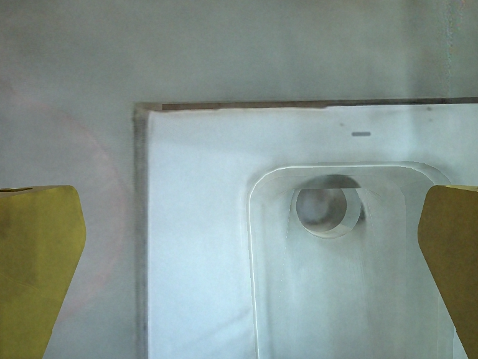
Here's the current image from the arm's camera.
Q: I want to know the distance between the gripper fingertips and pixel (242, 192). (Unit: cm)
A: 32.0
Q: Would the hand remain short of pixel (201, 244) following a 10 cm forward move along its axis? Yes or no?
A: yes
Q: wrist view, how much up or down to line the jaws with pixel (201, 244) (cm)? Positive means down.
A: 19.6
Q: Figure out whether pixel (201, 244) lies left or right of the hand.
A: left
Q: How much approach distance remains between the fingertips and pixel (169, 208) (cm)?
A: 27.7
Q: left or right of the jaws: pixel (169, 208)
A: left
